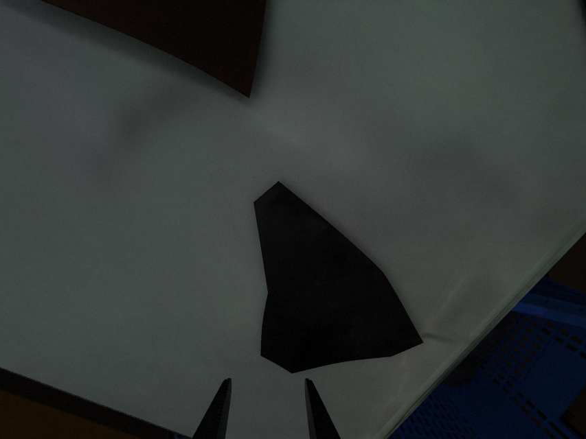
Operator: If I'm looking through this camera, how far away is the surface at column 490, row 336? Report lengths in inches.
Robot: approx. 24.7 inches
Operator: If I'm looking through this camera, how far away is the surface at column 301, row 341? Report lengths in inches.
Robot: approx. 5.3 inches
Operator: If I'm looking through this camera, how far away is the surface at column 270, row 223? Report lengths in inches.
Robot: approx. 4.5 inches
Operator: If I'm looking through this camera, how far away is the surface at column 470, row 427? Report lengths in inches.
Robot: approx. 23.8 inches
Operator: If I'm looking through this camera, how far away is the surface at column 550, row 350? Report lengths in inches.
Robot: approx. 22.4 inches
